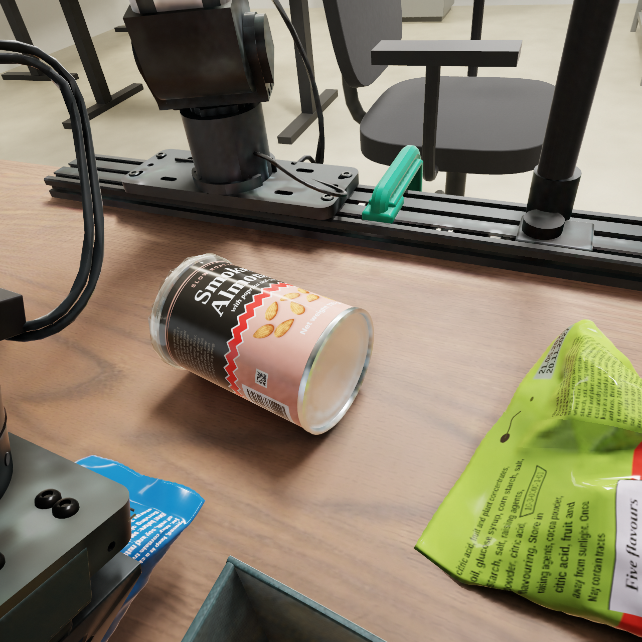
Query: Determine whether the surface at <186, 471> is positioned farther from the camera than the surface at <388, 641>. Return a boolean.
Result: True
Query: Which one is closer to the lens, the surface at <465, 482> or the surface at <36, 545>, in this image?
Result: The surface at <36, 545>.
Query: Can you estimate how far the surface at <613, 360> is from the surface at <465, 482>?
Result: 0.084m.
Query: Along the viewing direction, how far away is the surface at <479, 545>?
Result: 0.214m.
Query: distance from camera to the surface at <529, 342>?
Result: 0.308m.
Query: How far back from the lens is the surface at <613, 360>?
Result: 0.223m.
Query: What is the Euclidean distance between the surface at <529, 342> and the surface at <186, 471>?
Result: 0.207m.
